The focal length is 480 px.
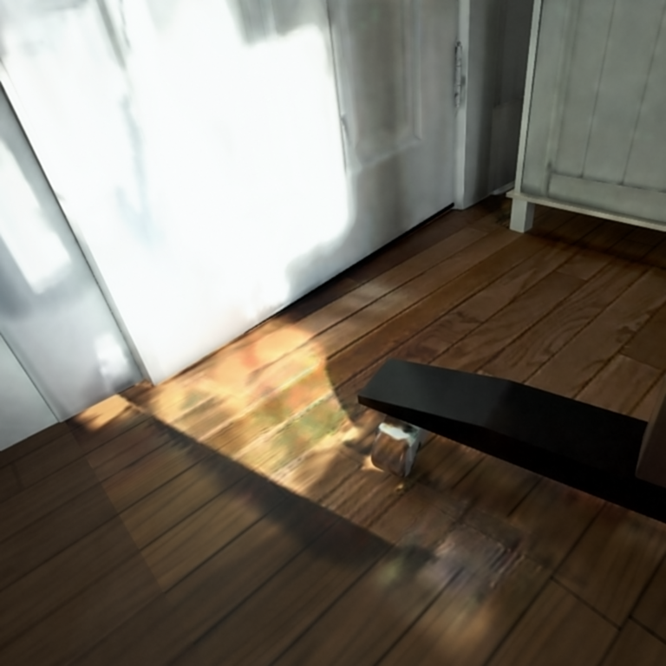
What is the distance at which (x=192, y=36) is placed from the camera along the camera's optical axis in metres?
0.558

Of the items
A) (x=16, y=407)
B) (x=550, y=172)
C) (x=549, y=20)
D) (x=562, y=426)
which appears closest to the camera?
(x=562, y=426)

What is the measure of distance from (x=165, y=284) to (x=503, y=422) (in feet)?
1.489

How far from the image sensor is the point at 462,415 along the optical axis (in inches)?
17.60

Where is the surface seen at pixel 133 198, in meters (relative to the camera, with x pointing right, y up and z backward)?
(-0.238, 0.161, -0.567)

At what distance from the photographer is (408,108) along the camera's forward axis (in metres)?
0.876

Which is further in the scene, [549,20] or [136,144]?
[549,20]

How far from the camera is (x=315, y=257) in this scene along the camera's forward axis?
2.690ft

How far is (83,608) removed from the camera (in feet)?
1.404

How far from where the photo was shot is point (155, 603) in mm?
425

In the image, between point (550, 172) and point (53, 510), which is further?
point (550, 172)

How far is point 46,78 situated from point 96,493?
0.435 meters

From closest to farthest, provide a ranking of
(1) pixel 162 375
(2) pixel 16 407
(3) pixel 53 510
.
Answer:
(3) pixel 53 510
(2) pixel 16 407
(1) pixel 162 375

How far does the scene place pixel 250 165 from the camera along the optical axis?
672 millimetres

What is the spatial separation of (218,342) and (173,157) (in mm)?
272

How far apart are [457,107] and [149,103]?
25.43 inches

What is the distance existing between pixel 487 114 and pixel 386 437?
833 mm

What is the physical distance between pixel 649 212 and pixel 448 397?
1.811ft

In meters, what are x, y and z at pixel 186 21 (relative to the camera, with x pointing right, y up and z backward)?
(-0.169, 0.359, -0.547)

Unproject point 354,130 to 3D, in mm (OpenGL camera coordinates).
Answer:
(36, 339, -795)

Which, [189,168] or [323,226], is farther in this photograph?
[323,226]

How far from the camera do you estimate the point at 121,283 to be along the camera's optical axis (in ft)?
1.939

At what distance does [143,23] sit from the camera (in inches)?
20.36
